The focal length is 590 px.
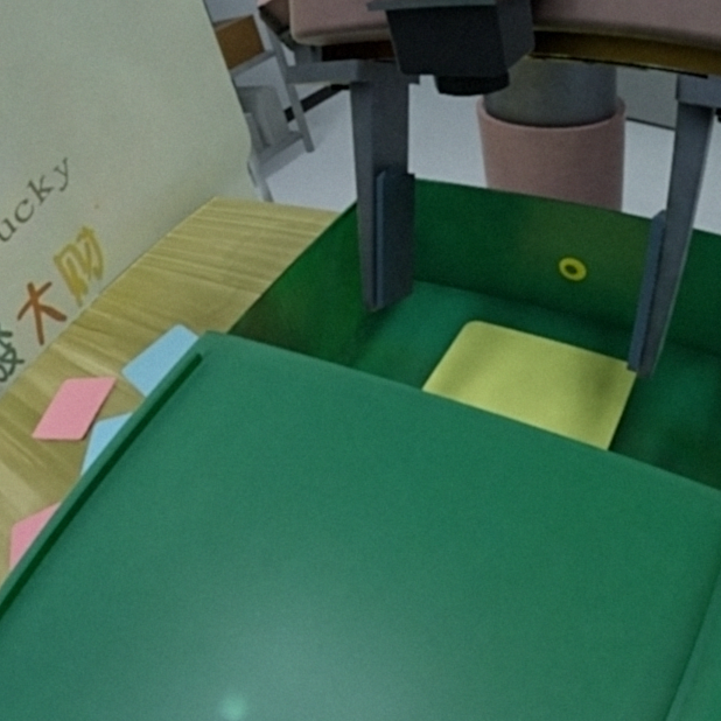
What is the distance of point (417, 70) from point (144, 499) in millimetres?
126

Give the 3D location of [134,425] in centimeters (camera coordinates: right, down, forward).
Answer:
(-6.8, 1.8, 16.9)

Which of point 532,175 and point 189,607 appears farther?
point 532,175

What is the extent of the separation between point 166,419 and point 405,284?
0.293 feet

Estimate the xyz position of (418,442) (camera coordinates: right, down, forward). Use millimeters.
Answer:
(14, 20, 143)

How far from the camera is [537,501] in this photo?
12.4 centimetres

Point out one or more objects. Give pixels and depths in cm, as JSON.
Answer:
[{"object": "pink card", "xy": [75, 408], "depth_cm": 54.1}]

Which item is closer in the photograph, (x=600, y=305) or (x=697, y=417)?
(x=697, y=417)

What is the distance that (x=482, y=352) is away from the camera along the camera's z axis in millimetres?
242

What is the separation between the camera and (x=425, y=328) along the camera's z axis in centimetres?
26.8

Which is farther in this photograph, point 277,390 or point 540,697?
point 277,390

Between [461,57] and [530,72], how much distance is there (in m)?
0.528

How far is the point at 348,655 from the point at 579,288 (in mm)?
187

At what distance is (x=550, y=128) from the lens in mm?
587

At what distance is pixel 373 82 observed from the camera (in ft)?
0.536

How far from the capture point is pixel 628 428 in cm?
20.6

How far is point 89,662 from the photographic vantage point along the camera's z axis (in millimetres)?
120

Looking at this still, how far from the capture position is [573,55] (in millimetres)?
124
